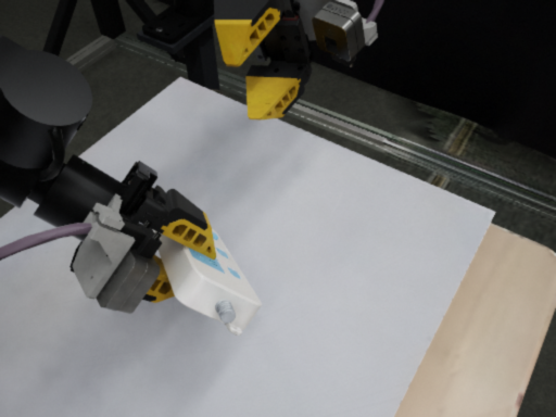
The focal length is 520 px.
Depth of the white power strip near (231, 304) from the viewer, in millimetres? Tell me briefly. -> Roughly 412 mm from the viewpoint.
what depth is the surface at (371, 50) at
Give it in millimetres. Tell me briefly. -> Close to 1725 mm.
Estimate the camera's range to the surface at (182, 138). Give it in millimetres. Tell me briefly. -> The surface at (182, 138) sits about 720 mm away.
